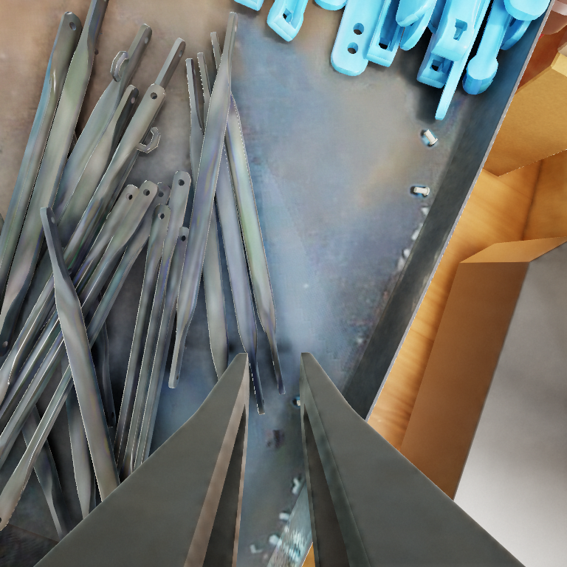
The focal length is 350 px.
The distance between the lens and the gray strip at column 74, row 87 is 0.105 m.
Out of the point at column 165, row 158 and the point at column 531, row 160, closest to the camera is the point at column 165, row 158.
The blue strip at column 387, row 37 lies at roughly 0.109 m from the camera.
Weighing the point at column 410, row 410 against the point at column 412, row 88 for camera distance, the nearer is the point at column 412, row 88.
